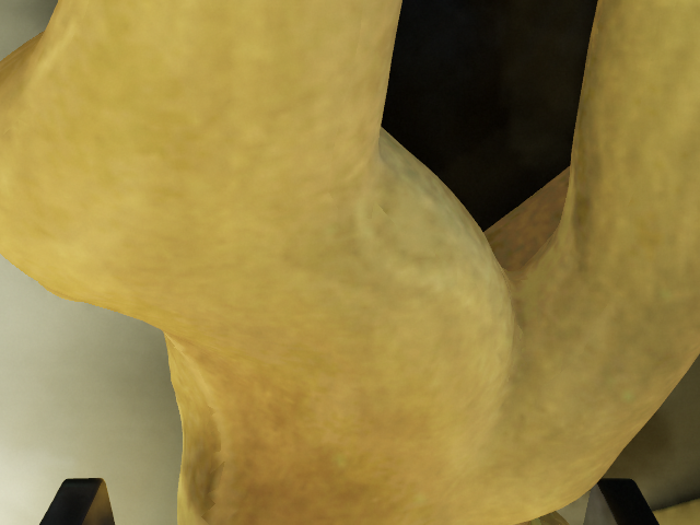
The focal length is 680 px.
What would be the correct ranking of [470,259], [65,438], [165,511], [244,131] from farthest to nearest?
[165,511]
[65,438]
[470,259]
[244,131]

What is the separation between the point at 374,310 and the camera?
0.258ft

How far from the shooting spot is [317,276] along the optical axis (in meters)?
0.076

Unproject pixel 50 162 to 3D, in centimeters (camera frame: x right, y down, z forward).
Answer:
(-3.2, -1.1, 7.2)

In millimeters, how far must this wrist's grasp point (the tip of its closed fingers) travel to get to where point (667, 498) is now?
124

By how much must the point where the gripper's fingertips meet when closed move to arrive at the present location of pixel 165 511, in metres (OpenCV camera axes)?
(-0.057, 0.038, 0.076)

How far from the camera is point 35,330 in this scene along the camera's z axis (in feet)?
0.522

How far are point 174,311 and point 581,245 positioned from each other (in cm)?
5.4

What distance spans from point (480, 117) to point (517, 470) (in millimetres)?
63

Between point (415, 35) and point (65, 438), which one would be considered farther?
point (65, 438)

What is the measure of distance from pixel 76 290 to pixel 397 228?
40 millimetres

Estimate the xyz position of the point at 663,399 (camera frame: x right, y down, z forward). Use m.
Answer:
(0.044, 0.019, 0.095)

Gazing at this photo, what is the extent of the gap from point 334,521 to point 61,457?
12.4cm

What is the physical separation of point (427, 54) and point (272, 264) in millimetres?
60

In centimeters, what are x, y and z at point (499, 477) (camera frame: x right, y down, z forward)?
(2.2, 3.1, 9.9)

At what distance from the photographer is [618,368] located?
90 millimetres

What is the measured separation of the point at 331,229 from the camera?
0.243 ft

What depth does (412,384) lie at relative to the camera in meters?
0.086

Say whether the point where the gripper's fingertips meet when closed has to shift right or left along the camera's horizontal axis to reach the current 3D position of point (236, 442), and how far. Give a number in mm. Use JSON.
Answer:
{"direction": "left", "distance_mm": 18}

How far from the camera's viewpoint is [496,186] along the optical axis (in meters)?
0.134

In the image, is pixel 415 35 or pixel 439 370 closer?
pixel 439 370

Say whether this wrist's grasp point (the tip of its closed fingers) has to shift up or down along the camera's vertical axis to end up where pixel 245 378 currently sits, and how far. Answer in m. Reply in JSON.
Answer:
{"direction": "up", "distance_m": 0.023}

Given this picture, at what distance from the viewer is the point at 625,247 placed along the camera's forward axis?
3.37 inches

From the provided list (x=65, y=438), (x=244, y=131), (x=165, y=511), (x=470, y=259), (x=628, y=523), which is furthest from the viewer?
(x=165, y=511)

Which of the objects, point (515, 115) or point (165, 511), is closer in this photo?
point (515, 115)

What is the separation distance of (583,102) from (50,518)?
0.101 meters

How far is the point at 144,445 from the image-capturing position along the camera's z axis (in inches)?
7.40
